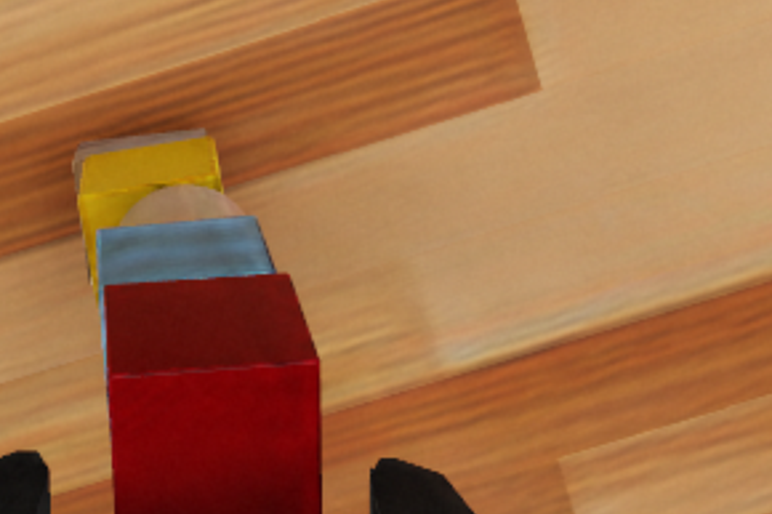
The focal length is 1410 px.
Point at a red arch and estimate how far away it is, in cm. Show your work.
Location: (211, 411)
Endpoints: (112, 473), (321, 463)
Size in pixels = sqrt((321 - 112)^2 + (473 - 463)^2) = 209 px
Real size ≈ 2.9 cm
Depth = focal length * real size / size in pixels = 1410 * 2.9 / 209 = 19.6 cm
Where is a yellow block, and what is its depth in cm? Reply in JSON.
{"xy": [123, 169], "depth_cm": 29.3}
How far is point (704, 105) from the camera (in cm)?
32.3
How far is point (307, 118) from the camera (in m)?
0.32
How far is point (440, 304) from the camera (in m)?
0.33
